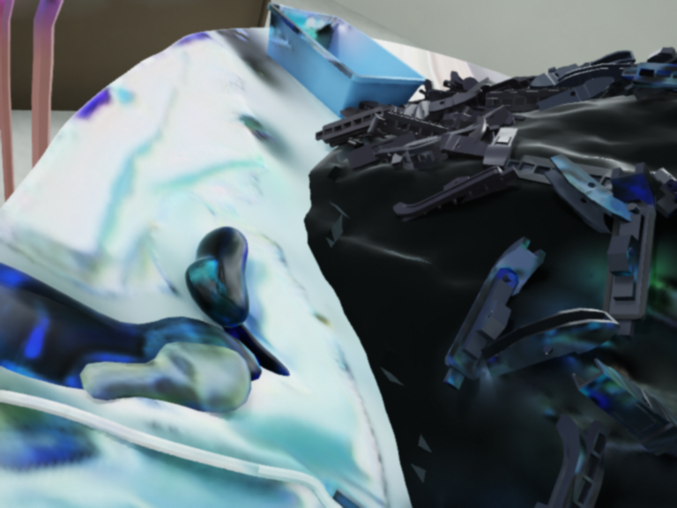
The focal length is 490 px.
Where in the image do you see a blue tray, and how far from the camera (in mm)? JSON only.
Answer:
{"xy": [349, 74], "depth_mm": 440}

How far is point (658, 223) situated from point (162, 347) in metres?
0.226

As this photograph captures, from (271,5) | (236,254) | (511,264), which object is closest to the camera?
(511,264)

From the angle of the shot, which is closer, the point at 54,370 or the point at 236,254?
the point at 54,370

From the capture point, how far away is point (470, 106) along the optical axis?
1.301ft

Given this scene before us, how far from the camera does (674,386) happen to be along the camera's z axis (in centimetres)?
18.6

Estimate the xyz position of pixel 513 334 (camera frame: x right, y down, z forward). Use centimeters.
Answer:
(7.5, 3.4, 20.7)

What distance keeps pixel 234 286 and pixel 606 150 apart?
23.1cm

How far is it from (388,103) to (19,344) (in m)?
0.407

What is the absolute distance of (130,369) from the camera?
7.52 inches

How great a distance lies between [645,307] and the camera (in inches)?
7.77

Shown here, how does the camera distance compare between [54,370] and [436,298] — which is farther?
[436,298]

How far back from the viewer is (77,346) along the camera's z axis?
0.193 metres

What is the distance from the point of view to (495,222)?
265 mm

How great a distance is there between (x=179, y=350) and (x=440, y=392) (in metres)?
0.118

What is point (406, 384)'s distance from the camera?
0.237 metres

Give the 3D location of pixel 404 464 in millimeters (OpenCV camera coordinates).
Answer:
(29, 91, 211)

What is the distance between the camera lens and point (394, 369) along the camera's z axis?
0.246m
